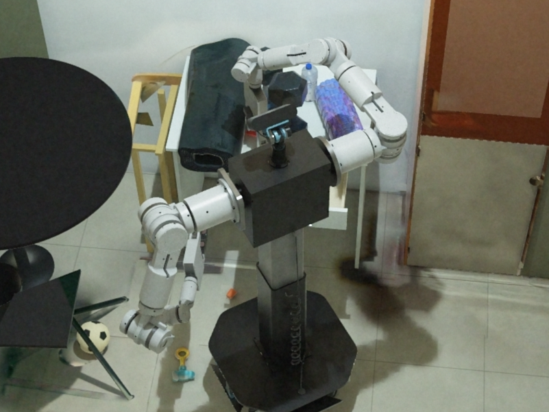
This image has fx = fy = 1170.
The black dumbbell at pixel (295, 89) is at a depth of 4.29 m.
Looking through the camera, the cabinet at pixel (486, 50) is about 4.09 m away.
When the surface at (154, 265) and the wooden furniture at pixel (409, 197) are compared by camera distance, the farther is the wooden furniture at pixel (409, 197).
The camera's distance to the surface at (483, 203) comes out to 4.75 m.
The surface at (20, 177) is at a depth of 4.46 m.
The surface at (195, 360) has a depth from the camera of 4.87 m.
